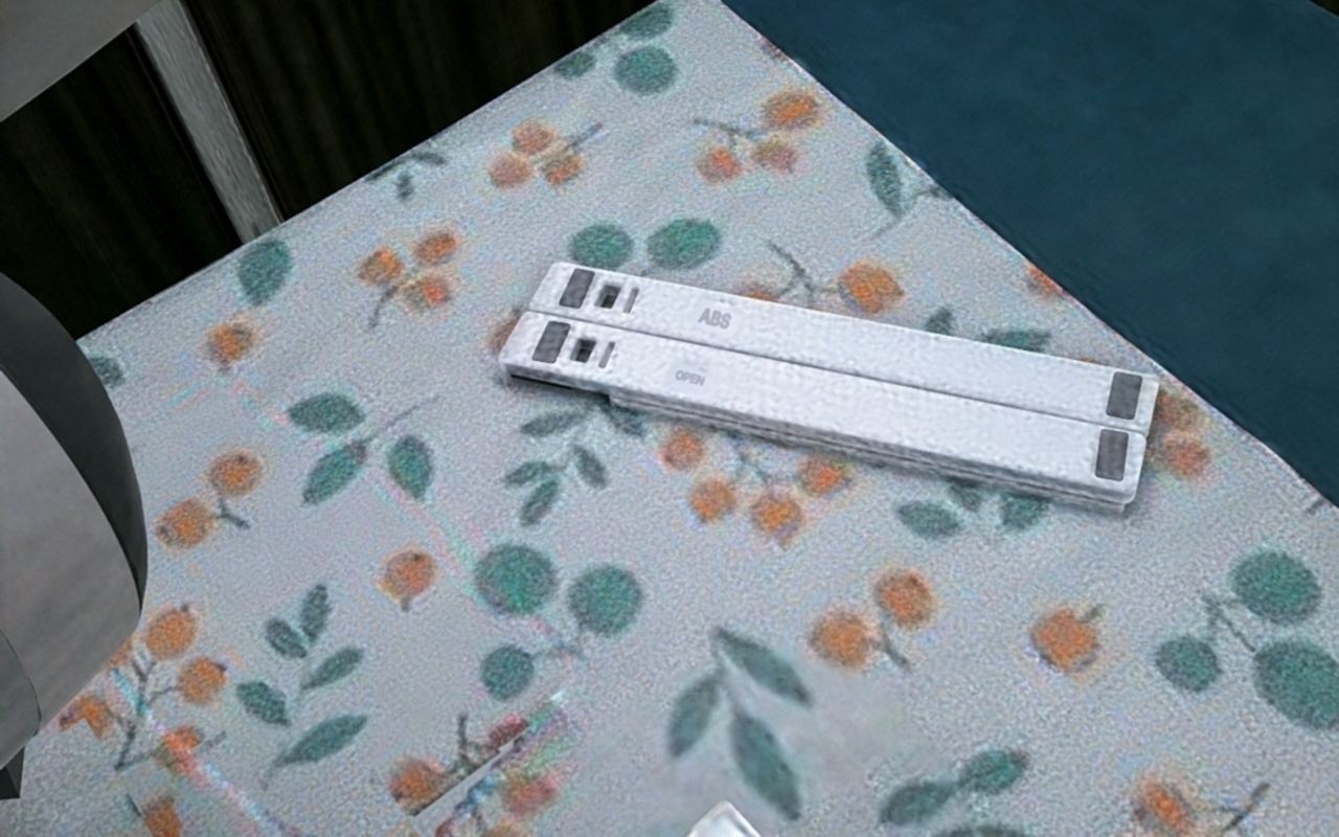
How long is the white long box near (671, 362), as best you can tell in cm?
close to 26.5 cm
Range to the white long box near (671, 362) in cm?
I'd say 62.1 cm.
